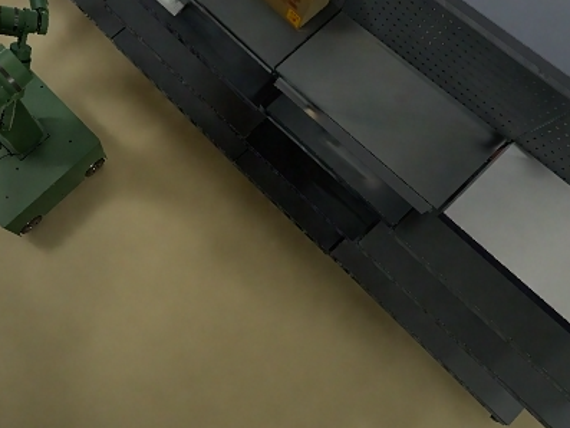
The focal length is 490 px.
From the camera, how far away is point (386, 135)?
4.810 feet

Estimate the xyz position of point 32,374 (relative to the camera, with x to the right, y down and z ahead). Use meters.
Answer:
(-1.126, 0.737, 2.049)

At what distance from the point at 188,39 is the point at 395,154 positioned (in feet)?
2.650

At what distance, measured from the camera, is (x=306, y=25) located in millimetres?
1488

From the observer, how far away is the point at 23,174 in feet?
6.222

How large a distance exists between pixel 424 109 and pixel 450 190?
227 mm

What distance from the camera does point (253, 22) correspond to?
57.25 inches

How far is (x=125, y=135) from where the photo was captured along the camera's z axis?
92.52 inches

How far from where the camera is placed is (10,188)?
6.143ft

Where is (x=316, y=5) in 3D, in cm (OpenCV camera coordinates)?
(7.5, -58.4, 141.2)

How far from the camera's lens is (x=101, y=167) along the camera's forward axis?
2291 mm

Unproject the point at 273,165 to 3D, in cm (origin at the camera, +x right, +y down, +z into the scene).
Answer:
(-6.7, -19.1, 201.4)

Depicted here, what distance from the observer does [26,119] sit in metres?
1.717

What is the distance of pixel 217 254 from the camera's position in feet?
7.700

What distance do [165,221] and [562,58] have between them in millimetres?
1741
